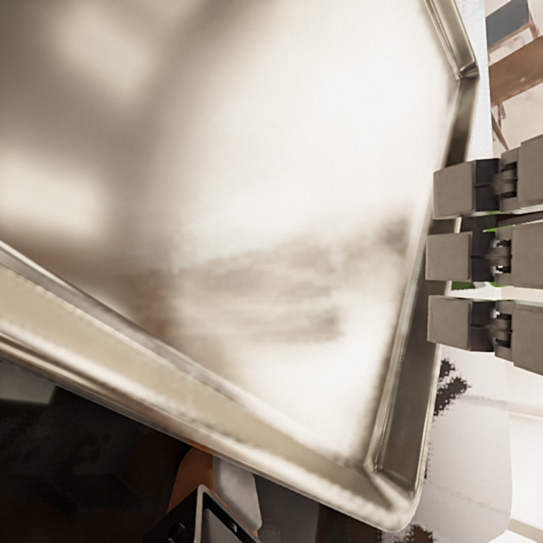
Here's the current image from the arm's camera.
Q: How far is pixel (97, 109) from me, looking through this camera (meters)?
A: 0.114 meters
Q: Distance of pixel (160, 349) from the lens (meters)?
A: 0.116 meters
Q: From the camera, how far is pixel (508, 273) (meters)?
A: 0.160 meters
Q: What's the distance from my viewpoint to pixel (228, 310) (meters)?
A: 0.140 meters
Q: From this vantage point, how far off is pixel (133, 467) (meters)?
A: 0.108 meters
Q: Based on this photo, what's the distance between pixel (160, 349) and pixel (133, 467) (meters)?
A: 0.042 meters
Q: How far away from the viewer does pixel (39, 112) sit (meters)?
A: 0.102 meters
